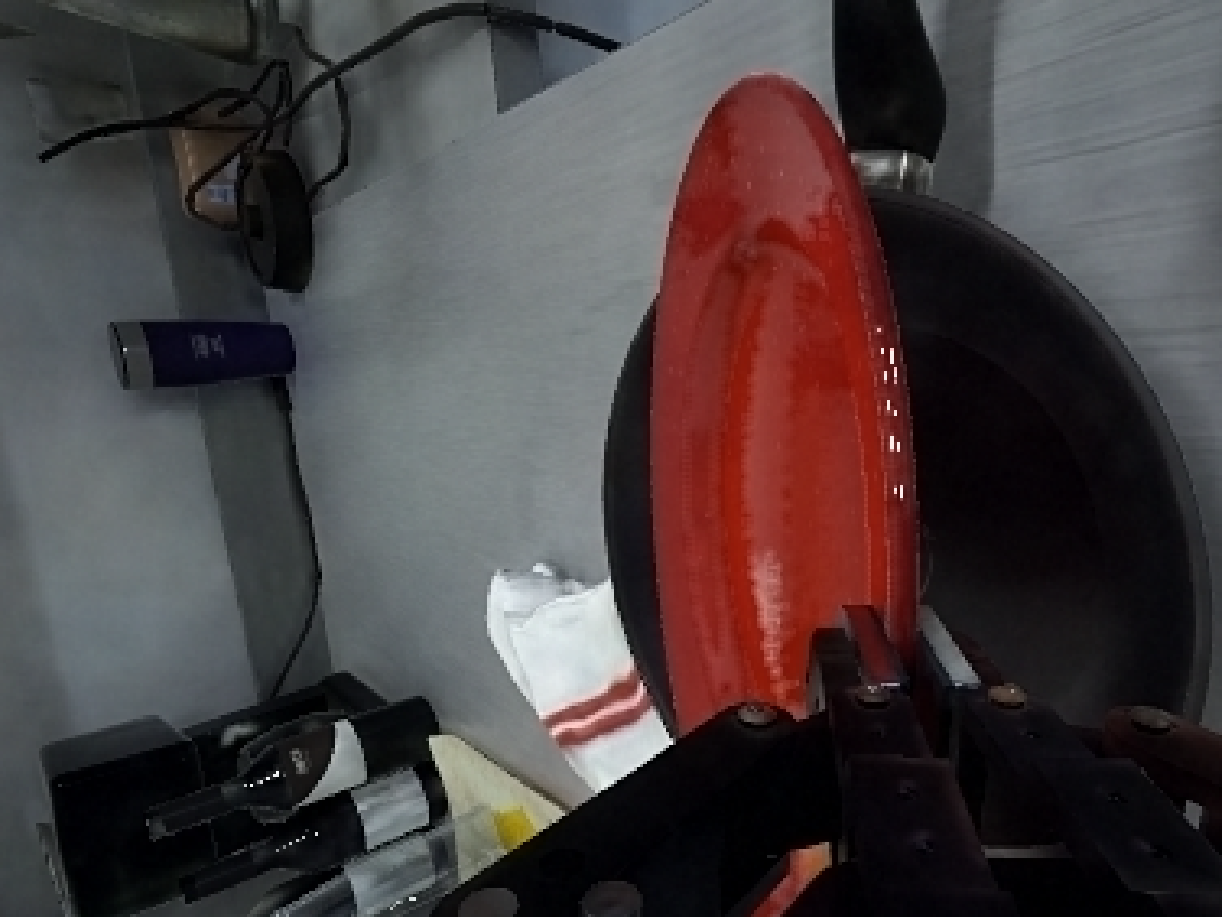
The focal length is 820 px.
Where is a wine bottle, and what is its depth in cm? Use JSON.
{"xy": [333, 843], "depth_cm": 84.4}
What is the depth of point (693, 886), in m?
0.103
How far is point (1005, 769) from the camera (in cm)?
10.8
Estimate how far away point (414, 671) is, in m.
0.930
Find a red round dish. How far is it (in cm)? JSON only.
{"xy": [810, 437], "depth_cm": 23.8}
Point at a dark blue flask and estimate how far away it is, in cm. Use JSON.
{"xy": [180, 365], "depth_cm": 93.7}
